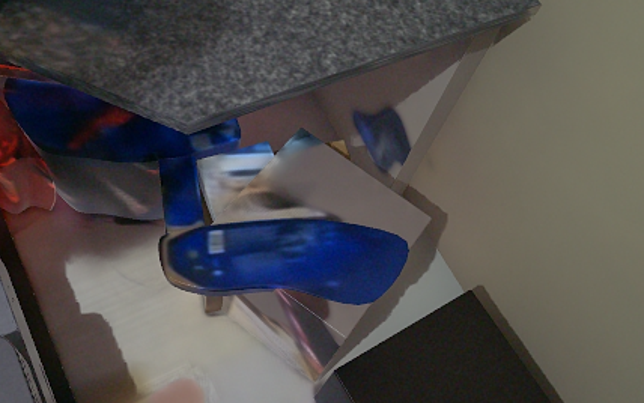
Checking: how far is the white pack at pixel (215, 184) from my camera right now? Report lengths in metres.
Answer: about 1.30 meters
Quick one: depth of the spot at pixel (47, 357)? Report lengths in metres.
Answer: about 1.41 meters
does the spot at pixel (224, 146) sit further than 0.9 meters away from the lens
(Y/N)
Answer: Y
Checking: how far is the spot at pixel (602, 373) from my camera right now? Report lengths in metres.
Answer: about 1.30 meters
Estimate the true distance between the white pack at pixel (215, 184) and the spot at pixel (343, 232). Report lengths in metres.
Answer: about 0.25 meters
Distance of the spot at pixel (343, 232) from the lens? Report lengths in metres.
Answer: about 1.28 meters
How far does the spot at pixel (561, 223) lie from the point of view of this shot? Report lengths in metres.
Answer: about 1.25 meters
